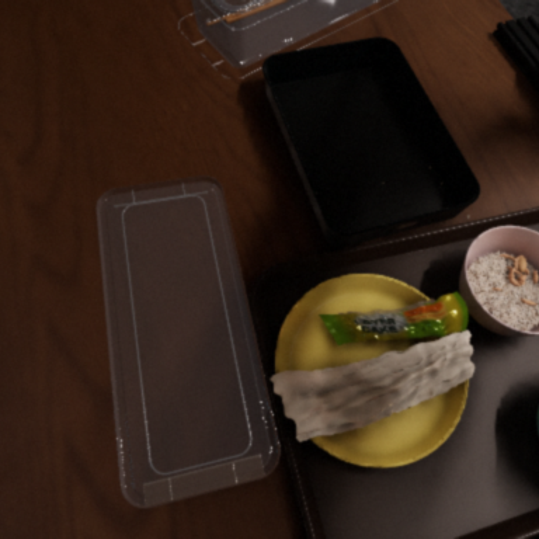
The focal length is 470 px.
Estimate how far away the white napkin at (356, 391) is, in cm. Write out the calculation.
Physical size ≈ 18.0 cm
Edge pixels: (285, 408), (474, 365)
Apparent size = √((474 - 285)² + (408 - 365)²) = 194 px
Depth = focal length × physical size / apparent size = 470 × 18.0 / 194 = 43.6 cm
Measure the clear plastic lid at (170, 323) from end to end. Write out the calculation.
Physical size ≈ 33.2 cm
Edge pixels: (143, 184), (205, 494)
Apparent size = √((205 - 143)² + (494 - 184)²) = 316 px
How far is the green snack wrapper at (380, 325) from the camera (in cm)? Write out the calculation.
Physical size ≈ 13.4 cm
Edge pixels: (331, 333), (467, 311)
Apparent size = √((467 - 331)² + (333 - 311)²) = 138 px
Depth = focal length × physical size / apparent size = 470 × 13.4 / 138 = 45.6 cm
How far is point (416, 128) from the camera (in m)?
0.603
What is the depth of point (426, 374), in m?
0.435
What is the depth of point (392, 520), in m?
0.407
